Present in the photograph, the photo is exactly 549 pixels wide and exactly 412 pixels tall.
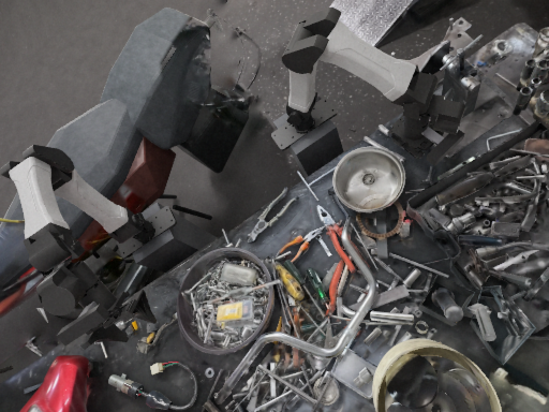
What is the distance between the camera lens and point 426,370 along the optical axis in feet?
2.554

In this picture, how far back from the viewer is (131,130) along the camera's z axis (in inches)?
56.01

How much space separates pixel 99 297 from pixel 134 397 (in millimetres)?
413

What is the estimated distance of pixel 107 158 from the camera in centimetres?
137.7

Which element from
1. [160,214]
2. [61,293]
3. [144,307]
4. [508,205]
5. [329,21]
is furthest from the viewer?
[160,214]

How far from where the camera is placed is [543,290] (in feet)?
2.846

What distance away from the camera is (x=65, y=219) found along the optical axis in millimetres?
1363

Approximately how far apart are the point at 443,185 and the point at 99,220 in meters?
0.871

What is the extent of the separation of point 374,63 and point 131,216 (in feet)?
2.456

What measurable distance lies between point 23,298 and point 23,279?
0.251 ft

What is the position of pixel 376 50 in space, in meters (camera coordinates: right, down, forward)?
(0.197, -0.298, 0.779)

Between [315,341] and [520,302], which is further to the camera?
[315,341]

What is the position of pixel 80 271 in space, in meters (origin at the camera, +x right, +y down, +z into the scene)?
(-0.375, 0.128, 0.784)

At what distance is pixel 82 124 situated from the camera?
1.461 m

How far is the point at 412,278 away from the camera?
96.4cm

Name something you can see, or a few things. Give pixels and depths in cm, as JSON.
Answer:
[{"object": "chrome handlebar", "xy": [346, 236], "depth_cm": 101.0}, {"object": "steel bowl", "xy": [373, 160], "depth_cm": 105.9}]

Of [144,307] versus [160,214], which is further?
[160,214]

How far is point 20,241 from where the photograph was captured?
1.362m
